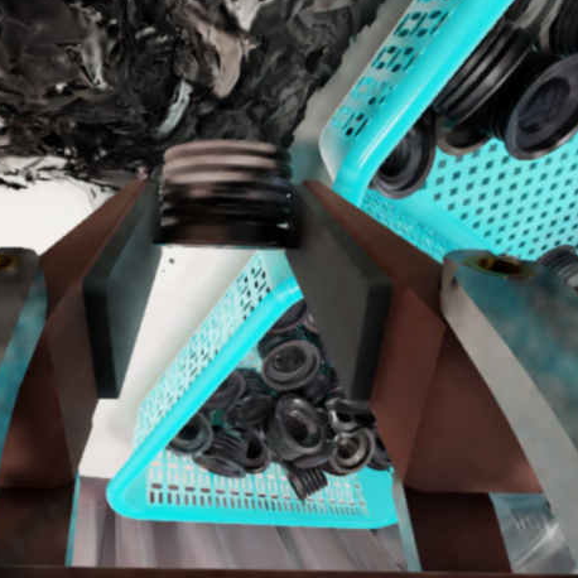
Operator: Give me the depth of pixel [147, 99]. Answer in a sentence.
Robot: Pixel [147, 99] has a depth from the camera of 5.2 in.
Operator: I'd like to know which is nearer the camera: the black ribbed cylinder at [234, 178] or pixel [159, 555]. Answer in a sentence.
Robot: Comparing the black ribbed cylinder at [234, 178] and pixel [159, 555], the smaller distance from the camera belongs to the black ribbed cylinder at [234, 178].
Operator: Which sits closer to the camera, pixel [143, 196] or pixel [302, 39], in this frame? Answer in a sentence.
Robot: In the comparison between pixel [143, 196] and pixel [302, 39], the closer to the camera is pixel [143, 196].
